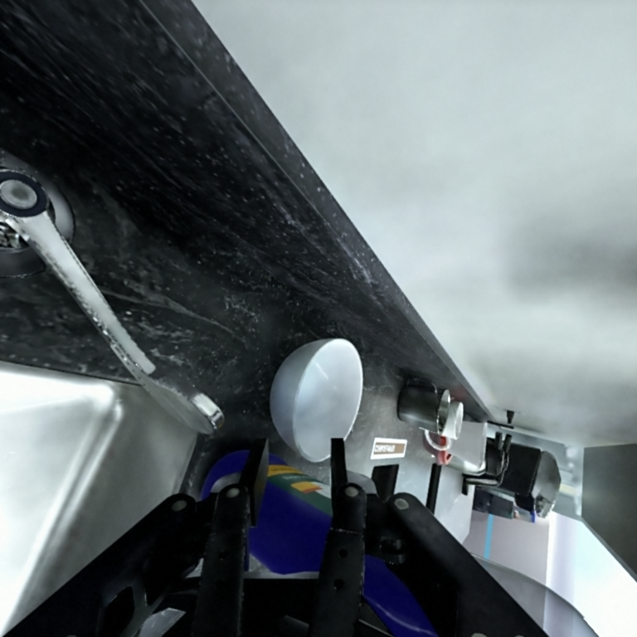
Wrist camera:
The Euclidean distance from the white bowl located at (312, 386) to the metal cup located at (430, 407) measures 302 mm.
The photo places the white bowl located at (312, 386) at a depth of 330 mm.
The spot at pixel (498, 197) lies at roughly 137 mm from the camera.
The camera sees the spot at pixel (565, 65) at a depth of 85 mm.
